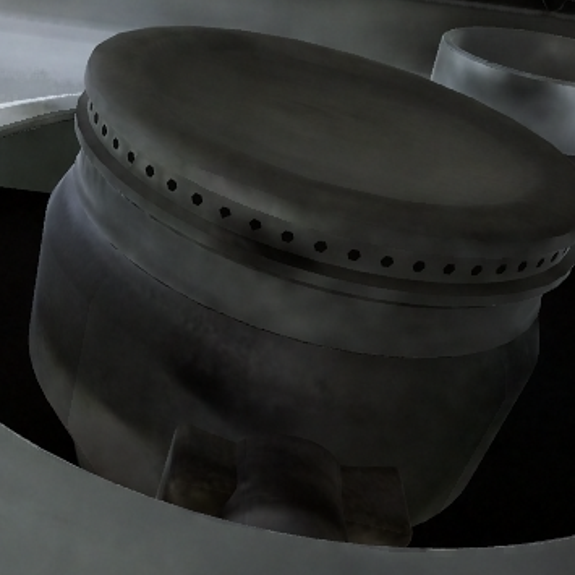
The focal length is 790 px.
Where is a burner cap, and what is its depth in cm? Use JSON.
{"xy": [339, 216], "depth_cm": 6.8}
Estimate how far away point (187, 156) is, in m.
0.072
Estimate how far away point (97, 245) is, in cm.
8.5
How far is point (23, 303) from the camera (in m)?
0.187
